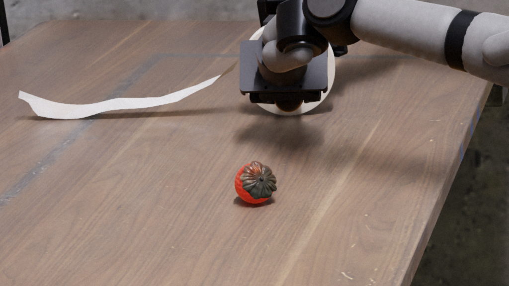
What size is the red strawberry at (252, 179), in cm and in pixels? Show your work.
Real size ≈ 4.4 cm
Edges: (243, 165), (266, 200)
Apparent size = √((266 - 243)² + (200 - 165)²) = 42 px
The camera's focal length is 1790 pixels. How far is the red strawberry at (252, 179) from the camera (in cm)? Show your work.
Depth = focal length · real size / apparent size = 1790 · 4.4 / 42 = 187.5 cm
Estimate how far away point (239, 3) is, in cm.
276.6
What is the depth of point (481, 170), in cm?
275.4
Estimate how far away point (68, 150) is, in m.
2.13
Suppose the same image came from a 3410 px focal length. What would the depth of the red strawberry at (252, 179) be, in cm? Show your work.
Depth = focal length · real size / apparent size = 3410 · 4.4 / 42 = 357.2 cm
